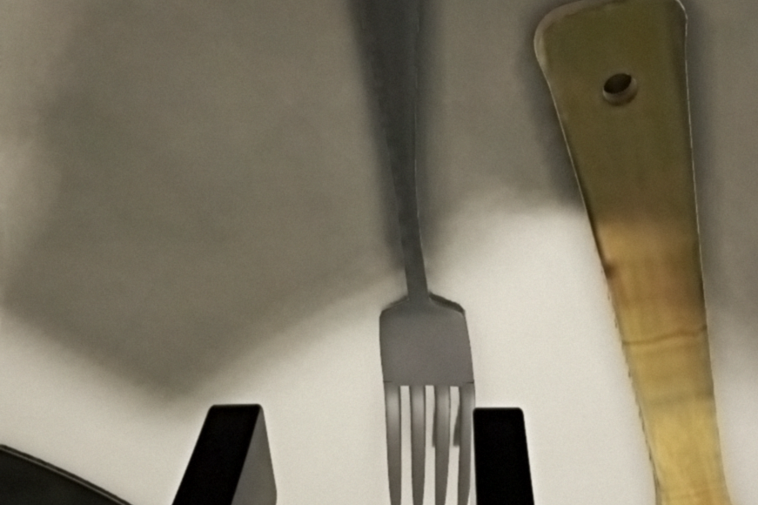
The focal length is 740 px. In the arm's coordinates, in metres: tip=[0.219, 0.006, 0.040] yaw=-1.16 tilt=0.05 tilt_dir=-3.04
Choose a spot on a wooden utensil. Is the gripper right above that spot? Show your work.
Wooden utensil: at (610, 151)
Where the gripper would land: (401, 182)
Error right in the image ≈ 0.048 m
Error up in the image ≈ 0.008 m
Image right, in the arm's axes = (cos(yaw), sin(yaw)) = (cos(-1.16), sin(-1.16)) = (0.399, -0.917)
Image up, in the arm's axes = (-sin(yaw), cos(yaw)) = (0.917, 0.399)
Move = error right * image right + error up * image up = 0.048 * (0.399, -0.917) + 0.008 * (0.917, 0.399) = (0.026, -0.041) m
New position = tip + move = (0.219, 0.006) + (0.026, -0.041) = (0.245, -0.035) m
Length of the move = sqrt(0.026^2 + (-0.041)^2) = 0.049 m
Lined up (within 0.02 m)? 0.049 >= 0.02, so no
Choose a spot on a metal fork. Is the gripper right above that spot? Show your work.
Metal fork: at (428, 341)
Where the gripper would land: (401, 182)
Error right in the image ≈ 0.005 m
Error up in the image ≈ -0.056 m
Image right, in the arm's axes = (cos(yaw), sin(yaw)) = (cos(-1.16), sin(-1.16)) = (0.399, -0.917)
Image up, in the arm's axes = (-sin(yaw), cos(yaw)) = (0.917, 0.399)
Move = error right * image right + error up * image up = 0.005 * (0.399, -0.917) + (-0.056) * (0.917, 0.399) = (-0.049, -0.027) m
New position = tip + move = (0.219, 0.006) + (-0.049, -0.027) = (0.170, -0.021) m
Length of the move = sqrt((-0.049)^2 + (-0.027)^2) = 0.056 m
Lined up (within 0.02 m)? 0.056 >= 0.02, so no
